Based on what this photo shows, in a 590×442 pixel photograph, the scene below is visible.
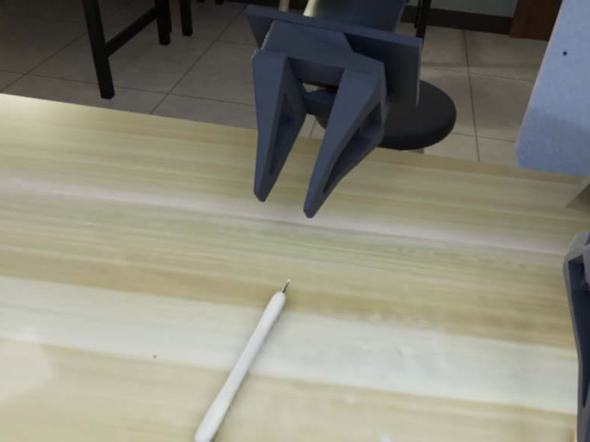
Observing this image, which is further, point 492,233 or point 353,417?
point 492,233

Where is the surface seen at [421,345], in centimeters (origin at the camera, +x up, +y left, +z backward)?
(-7.2, -7.3, -31.4)

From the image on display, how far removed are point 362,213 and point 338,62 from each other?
14.2 cm

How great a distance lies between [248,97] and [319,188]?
1955 mm

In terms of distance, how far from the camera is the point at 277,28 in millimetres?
307

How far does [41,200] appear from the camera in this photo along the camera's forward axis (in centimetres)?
40.6

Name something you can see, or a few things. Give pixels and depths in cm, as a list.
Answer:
- white dotting pen (229, 391): 27.7 cm

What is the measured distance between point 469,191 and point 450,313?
13.9cm

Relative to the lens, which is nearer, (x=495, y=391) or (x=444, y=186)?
(x=495, y=391)

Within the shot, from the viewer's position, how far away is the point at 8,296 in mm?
333

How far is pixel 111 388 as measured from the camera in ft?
0.938

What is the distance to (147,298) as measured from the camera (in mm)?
335

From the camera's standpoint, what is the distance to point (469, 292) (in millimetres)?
348

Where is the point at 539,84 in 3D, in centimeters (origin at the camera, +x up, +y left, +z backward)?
(14.5, -25.9, -57.1)

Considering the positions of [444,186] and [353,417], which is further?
[444,186]

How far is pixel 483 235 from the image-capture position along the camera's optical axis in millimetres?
394

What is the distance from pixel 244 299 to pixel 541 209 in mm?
246

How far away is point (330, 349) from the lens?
31.0 cm
